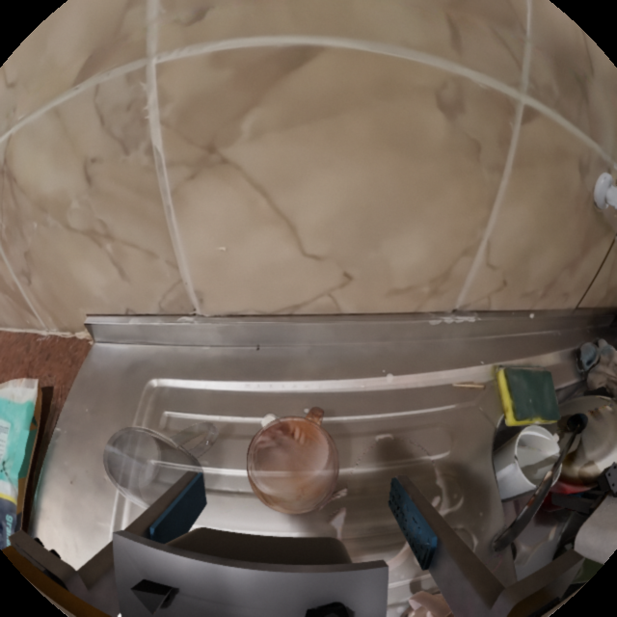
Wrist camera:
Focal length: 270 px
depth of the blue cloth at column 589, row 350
The blue cloth at column 589, row 350 sits about 31.0cm away.
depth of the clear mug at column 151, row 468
The clear mug at column 151, row 468 sits about 15.1cm away.
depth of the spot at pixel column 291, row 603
The spot at pixel column 291, row 603 sits about 1.3cm away.
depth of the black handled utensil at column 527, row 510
The black handled utensil at column 527, row 510 sits about 16.3cm away.
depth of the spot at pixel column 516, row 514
The spot at pixel column 516, row 514 sits about 23.5cm away.
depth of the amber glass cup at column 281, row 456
The amber glass cup at column 281, row 456 sits about 17.5cm away.
